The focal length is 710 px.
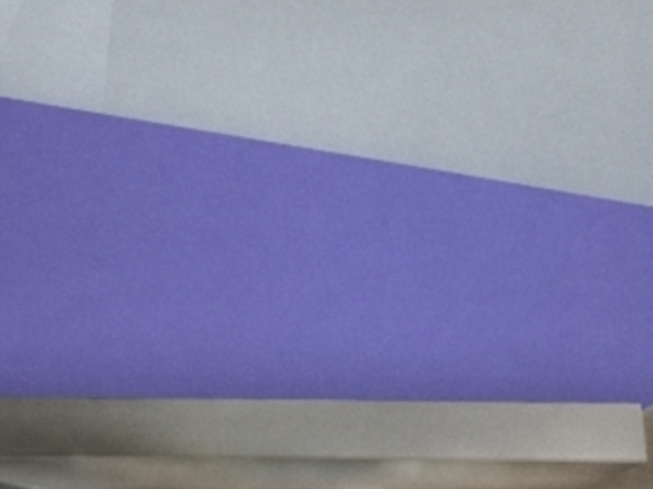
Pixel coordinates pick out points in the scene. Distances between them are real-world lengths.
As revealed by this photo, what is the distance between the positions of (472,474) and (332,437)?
18 mm

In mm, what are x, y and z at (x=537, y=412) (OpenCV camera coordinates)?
(22, 17, 72)

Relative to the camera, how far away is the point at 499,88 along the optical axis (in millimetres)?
121

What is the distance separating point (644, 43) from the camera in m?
0.124

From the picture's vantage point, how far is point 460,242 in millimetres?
108

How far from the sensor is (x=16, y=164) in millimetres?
114

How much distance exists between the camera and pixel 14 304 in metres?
0.105

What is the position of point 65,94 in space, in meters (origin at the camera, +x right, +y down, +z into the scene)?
(-0.043, -0.024, 0.121)

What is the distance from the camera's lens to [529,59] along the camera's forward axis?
123 mm

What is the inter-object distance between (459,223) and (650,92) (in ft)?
0.131

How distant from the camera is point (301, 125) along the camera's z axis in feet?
0.388

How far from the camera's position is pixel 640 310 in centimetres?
10.4

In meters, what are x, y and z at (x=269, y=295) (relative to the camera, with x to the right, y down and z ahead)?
(-0.008, 0.008, 0.105)

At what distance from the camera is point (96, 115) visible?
0.117m
